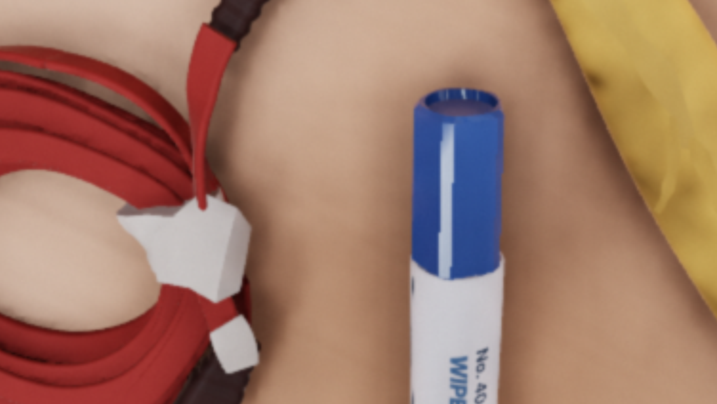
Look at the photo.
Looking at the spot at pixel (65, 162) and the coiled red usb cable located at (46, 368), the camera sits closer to the spot at pixel (65, 162).
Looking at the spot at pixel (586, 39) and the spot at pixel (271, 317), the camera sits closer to the spot at pixel (586, 39).
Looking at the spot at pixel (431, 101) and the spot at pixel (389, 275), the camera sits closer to the spot at pixel (431, 101).
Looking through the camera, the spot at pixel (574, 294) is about 0.180m away.
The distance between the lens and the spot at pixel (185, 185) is 0.166m.
